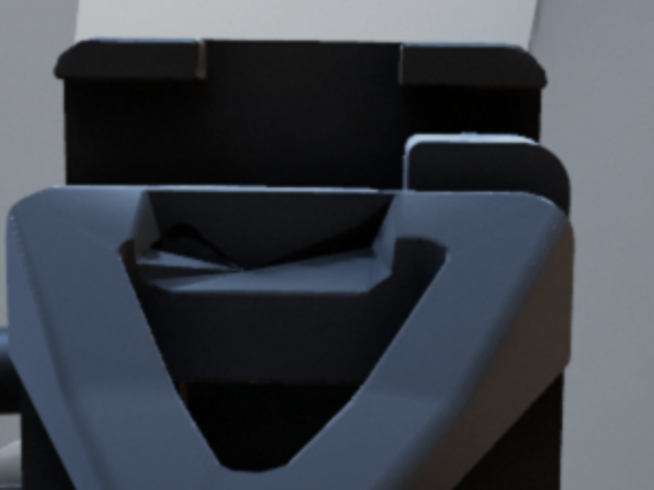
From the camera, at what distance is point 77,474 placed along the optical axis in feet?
0.419

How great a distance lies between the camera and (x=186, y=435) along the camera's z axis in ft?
0.407

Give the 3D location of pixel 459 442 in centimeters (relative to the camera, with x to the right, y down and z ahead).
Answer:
(1.2, 1.8, 13.1)

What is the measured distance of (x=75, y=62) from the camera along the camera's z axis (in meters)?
0.187

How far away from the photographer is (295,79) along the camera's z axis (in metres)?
0.194

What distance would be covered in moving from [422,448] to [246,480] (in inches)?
0.65

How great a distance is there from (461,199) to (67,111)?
6.0 cm

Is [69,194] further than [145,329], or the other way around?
[69,194]

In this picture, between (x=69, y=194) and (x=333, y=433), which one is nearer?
(x=333, y=433)

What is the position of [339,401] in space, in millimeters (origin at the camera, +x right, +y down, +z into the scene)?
(2, 22, 200)

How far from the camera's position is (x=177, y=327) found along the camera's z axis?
162 mm

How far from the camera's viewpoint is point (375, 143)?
0.195 meters

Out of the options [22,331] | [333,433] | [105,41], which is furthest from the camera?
[105,41]

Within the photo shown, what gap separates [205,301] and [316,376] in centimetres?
1.5

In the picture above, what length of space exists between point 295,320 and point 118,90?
51 millimetres

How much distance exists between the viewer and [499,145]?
173mm

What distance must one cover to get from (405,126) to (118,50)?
1.57 inches

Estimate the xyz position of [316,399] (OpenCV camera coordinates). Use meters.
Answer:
(-0.001, 0.022, 0.200)

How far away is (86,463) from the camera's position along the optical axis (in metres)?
0.123

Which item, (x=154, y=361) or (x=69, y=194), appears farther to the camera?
(x=69, y=194)

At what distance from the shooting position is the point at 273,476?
0.117 metres

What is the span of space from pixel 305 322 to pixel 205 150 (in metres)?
0.043

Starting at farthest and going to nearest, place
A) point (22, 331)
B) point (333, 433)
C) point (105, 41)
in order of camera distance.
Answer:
point (105, 41), point (22, 331), point (333, 433)
